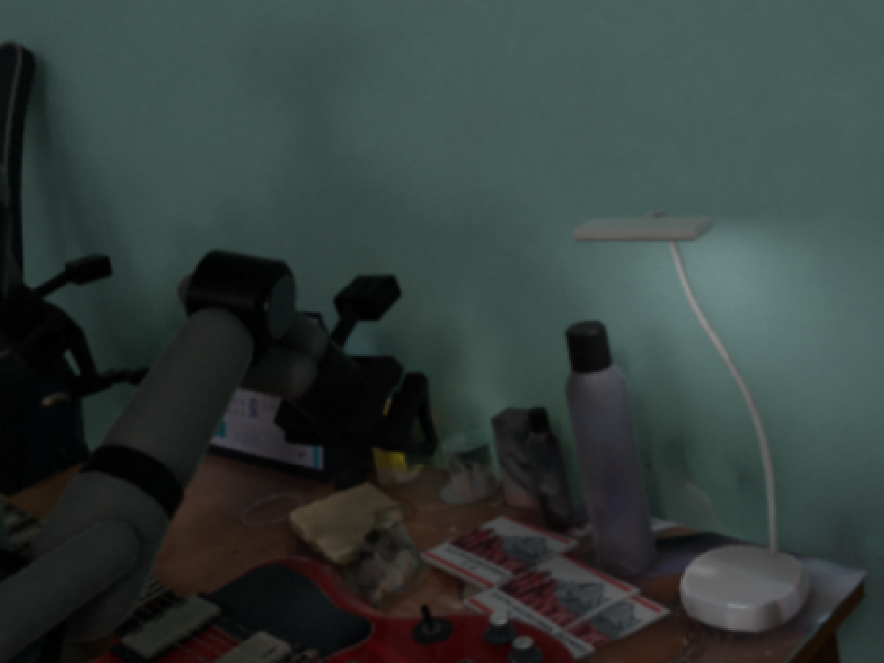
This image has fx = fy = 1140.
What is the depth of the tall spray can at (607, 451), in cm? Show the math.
Physical size ~ 22.1 cm
Edges: (584, 320), (629, 576)
Size in the image = sqrt((629 - 584)**2 + (576 - 320)**2) = 260 px
Depth = focal length * physical size / size in the image = 1140 * 22.1 / 260 = 96.9 cm
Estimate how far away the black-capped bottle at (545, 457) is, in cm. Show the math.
Physical size ~ 11.3 cm
Edges: (535, 407), (560, 523)
Size in the image = sqrt((560 - 535)**2 + (523 - 407)**2) = 119 px
Depth = focal length * physical size / size in the image = 1140 * 11.3 / 119 = 108.3 cm
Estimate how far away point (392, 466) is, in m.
1.222
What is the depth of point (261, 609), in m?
0.910
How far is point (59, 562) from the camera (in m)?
0.611
